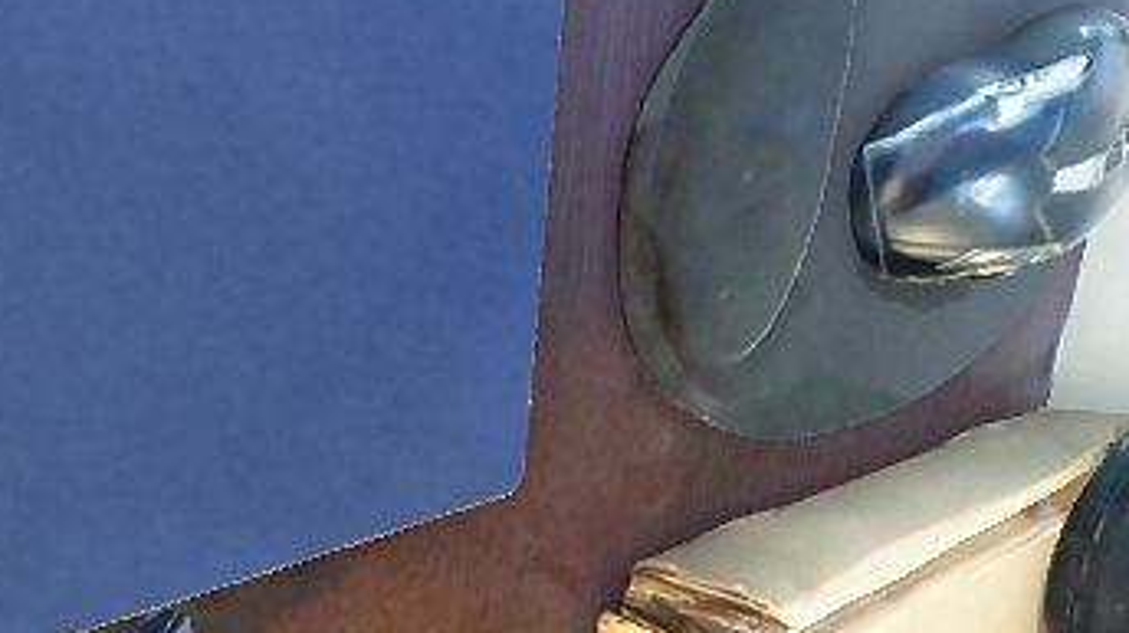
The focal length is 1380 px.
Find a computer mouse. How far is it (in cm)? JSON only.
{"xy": [1058, 126], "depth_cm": 37.9}
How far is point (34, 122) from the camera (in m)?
0.219
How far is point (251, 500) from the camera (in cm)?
27.0
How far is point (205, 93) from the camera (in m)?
0.236
